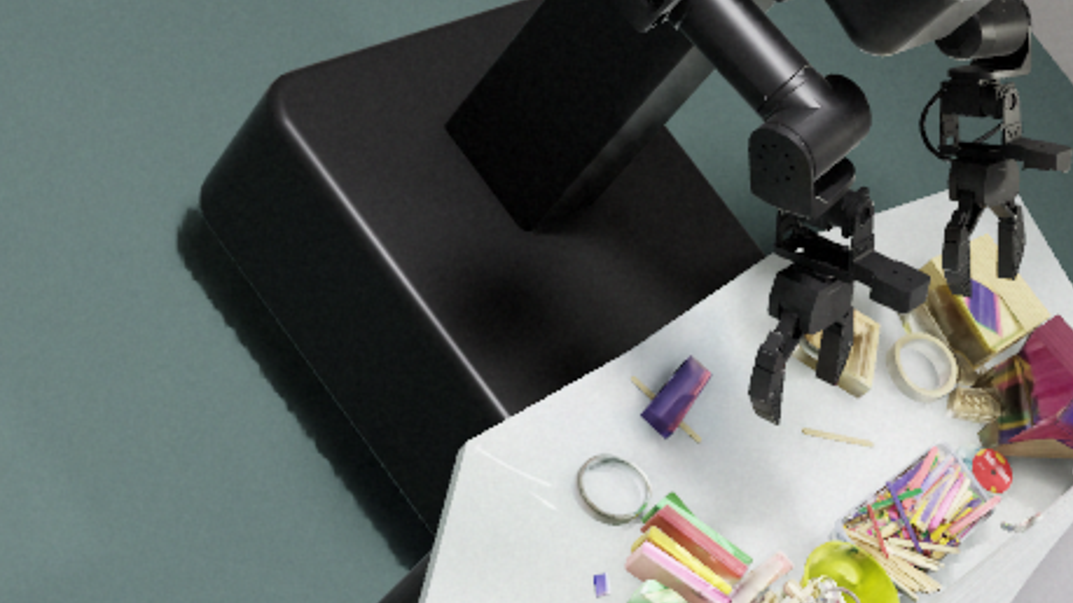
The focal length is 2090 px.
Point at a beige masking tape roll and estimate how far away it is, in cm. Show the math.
Pixel: (947, 379)
Endpoints: (895, 341), (946, 392)
Size in the image = √((946 - 895)² + (392 - 341)²) = 72 px
True size ≈ 9.3 cm
Depth = focal length × true size / size in the image = 2090 × 9.3 / 72 = 270.0 cm
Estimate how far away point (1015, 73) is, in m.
2.60
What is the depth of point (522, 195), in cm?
261.2
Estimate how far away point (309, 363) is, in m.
2.60
